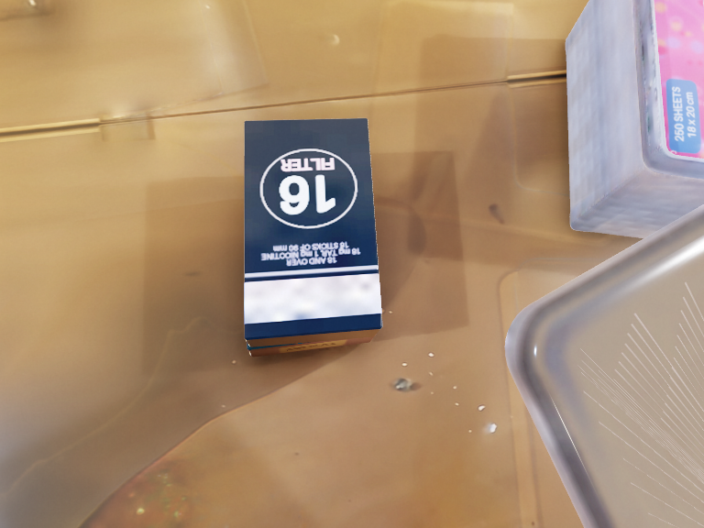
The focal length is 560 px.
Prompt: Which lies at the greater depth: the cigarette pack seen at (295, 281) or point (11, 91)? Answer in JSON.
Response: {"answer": "point (11, 91)"}

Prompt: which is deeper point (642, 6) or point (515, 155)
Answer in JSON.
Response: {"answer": "point (515, 155)"}

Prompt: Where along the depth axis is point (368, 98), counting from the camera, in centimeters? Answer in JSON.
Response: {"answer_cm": 31.0}

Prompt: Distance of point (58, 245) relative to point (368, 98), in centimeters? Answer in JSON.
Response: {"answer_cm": 17.8}

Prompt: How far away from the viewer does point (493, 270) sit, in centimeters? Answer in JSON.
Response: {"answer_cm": 28.7}

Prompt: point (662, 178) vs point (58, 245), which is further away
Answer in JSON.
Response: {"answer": "point (58, 245)"}

